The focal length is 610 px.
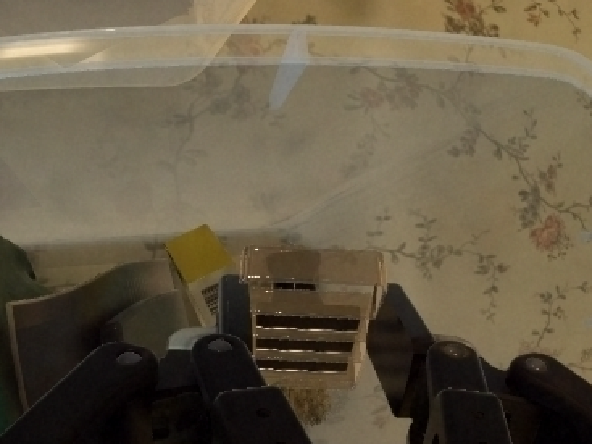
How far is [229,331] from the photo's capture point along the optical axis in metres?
0.134

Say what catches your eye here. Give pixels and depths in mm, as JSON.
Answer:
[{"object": "clear plastic case", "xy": [315, 344], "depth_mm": 182}]

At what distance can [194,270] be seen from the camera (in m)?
0.306

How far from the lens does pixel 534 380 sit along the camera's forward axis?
0.121m

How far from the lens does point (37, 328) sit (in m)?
0.177

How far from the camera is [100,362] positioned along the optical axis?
0.111 m

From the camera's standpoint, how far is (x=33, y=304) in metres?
0.177

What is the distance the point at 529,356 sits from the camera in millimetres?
130

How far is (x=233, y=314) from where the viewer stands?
0.463ft

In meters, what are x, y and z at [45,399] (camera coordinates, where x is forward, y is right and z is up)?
(0.097, -0.043, -0.031)
